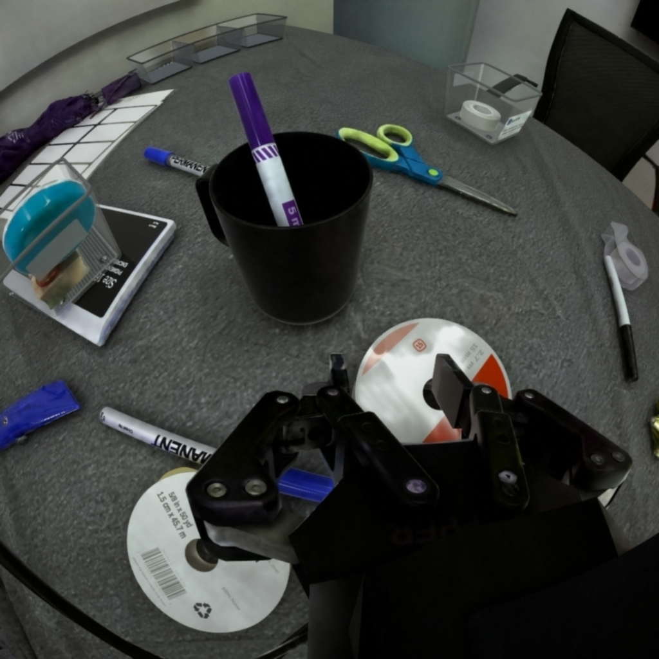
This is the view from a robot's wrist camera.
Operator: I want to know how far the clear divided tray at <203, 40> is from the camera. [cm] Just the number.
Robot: 43.6
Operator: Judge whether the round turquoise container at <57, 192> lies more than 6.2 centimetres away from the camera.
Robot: Yes.
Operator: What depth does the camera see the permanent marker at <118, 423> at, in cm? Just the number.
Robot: 18.6
